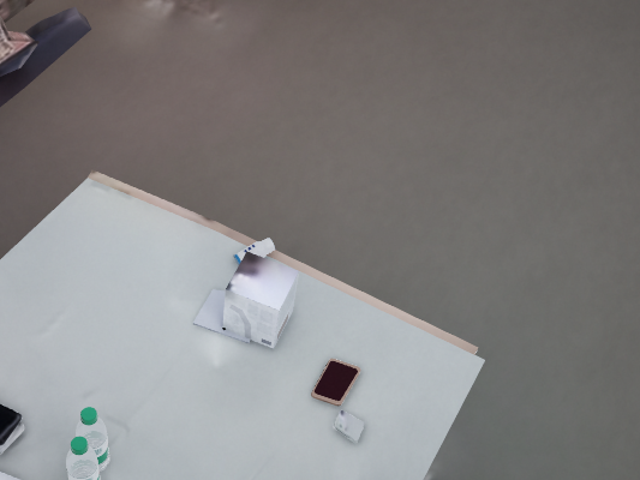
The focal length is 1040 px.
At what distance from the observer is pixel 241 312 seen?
2501 mm

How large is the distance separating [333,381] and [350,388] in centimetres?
4.4

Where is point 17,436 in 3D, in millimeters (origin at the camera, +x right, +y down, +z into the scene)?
(-676, 439, 2352)

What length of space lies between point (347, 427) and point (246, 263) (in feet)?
1.500

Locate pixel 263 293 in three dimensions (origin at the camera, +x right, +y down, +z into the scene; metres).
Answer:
(-0.133, 0.126, 2.460)

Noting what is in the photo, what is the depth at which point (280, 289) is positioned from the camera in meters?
2.471

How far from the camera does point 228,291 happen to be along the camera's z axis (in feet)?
8.052

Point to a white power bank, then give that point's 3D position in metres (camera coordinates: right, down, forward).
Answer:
[18, 430], at (-0.673, 0.425, 2.349)

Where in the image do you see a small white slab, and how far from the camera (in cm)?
[354, 426], 245.2 cm

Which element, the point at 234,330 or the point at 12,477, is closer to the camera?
the point at 12,477

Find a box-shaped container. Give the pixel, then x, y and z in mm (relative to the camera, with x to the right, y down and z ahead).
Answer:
(270, 307), at (-115, 158, 2440)

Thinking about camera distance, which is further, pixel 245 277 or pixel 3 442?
pixel 245 277

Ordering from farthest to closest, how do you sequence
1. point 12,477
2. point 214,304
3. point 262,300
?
point 214,304
point 262,300
point 12,477

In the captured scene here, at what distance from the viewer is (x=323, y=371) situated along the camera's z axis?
8.328ft

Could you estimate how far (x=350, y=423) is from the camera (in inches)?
96.70

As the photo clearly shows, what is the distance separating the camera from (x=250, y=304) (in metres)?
2.461

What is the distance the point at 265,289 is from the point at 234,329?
16.6 centimetres

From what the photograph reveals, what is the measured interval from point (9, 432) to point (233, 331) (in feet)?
1.880

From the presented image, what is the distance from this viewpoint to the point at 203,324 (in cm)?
258.8

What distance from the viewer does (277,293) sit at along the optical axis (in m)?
2.464

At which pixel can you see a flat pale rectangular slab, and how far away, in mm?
(209,316), 2605 mm
